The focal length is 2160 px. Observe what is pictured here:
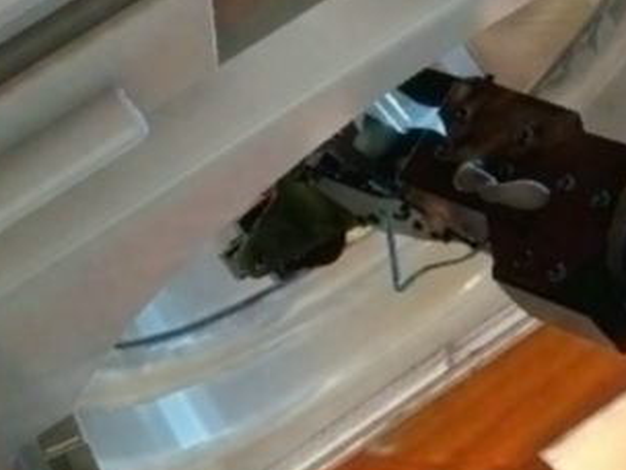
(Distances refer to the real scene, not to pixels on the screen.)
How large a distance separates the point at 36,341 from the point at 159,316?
0.220 m

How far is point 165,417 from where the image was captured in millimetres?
771

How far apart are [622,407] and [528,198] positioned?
32.9 cm

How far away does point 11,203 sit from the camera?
47.0 centimetres

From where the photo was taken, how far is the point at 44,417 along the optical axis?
24.25 inches

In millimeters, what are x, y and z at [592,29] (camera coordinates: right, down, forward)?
(101, -74, 777)

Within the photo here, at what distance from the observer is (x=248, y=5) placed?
50.2cm

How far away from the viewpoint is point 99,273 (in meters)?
0.544

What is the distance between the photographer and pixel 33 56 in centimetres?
45.6

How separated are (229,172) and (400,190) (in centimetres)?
12.5

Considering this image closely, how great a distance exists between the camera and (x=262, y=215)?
2.384 ft

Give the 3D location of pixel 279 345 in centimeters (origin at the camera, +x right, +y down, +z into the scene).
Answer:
(-1.3, 4.1, 81.3)

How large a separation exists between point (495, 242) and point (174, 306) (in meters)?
0.218

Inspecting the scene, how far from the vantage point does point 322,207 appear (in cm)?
73.2

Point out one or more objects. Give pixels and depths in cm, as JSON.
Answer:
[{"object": "washing machine soap drawer", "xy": [60, 124], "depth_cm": 47.6}]
